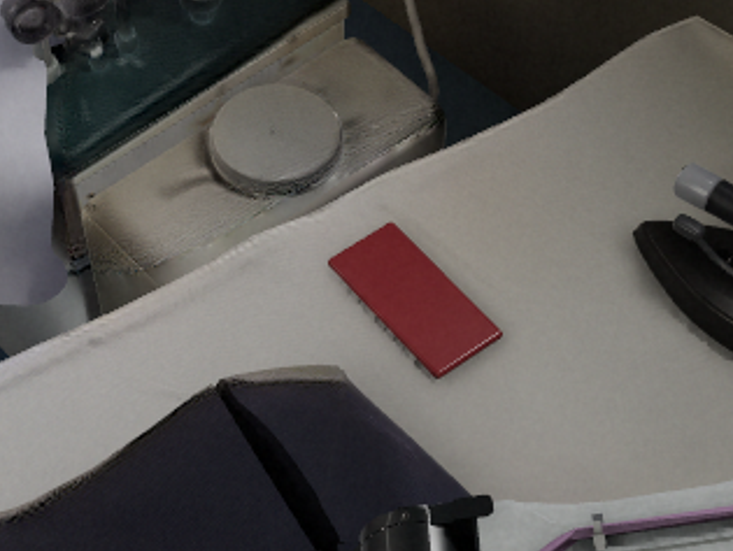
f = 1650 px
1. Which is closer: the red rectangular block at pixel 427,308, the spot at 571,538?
spot at 571,538
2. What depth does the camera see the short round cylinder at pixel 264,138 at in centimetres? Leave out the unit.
161.1
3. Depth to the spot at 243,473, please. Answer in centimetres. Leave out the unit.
113.8
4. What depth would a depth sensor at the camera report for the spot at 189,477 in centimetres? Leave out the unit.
114.9
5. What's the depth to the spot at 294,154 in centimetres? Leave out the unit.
160.0
